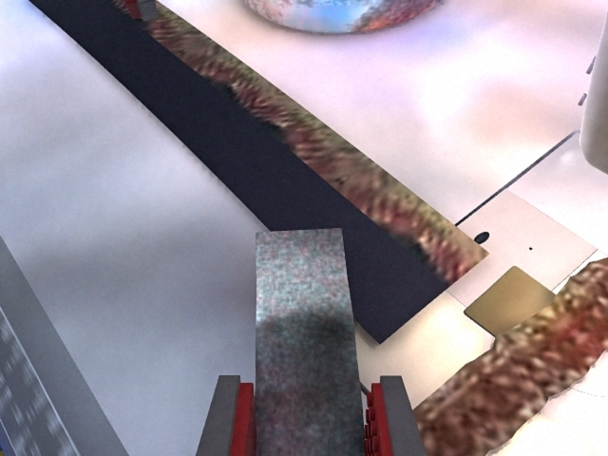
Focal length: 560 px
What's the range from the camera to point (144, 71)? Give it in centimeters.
The camera is 34 cm from point (144, 71).
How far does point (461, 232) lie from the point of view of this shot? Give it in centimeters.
The camera is 24 cm from point (461, 232).
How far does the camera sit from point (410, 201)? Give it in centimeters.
It's roughly 26 cm from the lens.
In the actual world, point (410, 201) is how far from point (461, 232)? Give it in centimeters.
I get 3 cm.
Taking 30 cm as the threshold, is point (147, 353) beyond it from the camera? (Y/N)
N
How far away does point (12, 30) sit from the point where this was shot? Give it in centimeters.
I'd say 38 cm.
